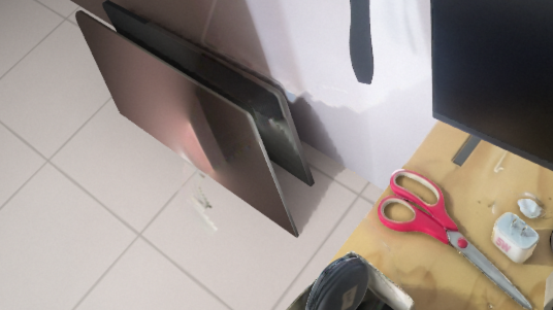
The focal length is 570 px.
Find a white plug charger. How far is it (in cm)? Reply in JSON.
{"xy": [503, 236], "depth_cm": 65.5}
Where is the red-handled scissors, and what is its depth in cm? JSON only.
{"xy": [489, 271], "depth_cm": 66.8}
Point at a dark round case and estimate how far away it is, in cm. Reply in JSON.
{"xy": [352, 279], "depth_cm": 60.5}
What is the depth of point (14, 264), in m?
1.679
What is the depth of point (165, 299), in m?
1.531
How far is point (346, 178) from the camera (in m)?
1.612
